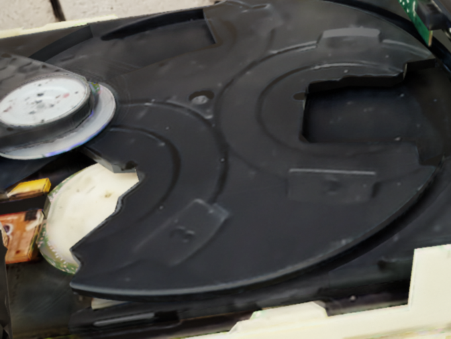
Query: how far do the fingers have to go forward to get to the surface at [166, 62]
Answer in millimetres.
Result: Approximately 248 mm
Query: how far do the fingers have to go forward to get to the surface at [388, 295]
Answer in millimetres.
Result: Approximately 110 mm
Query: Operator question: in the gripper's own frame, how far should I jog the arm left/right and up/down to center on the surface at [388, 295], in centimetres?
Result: Right: 4.1 cm, then down: 5.5 cm
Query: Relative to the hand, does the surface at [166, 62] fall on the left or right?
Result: Left
